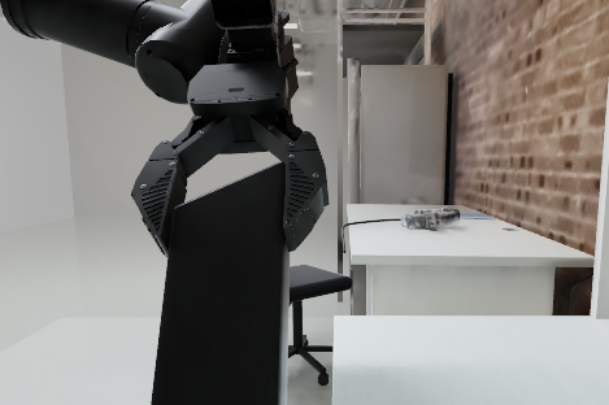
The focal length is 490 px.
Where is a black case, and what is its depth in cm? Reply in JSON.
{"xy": [233, 251], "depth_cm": 32.0}
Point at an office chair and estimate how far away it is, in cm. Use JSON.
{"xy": [305, 287], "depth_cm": 208.1}
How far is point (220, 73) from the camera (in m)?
0.408
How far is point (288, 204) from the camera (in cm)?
33.4
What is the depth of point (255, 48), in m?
0.413
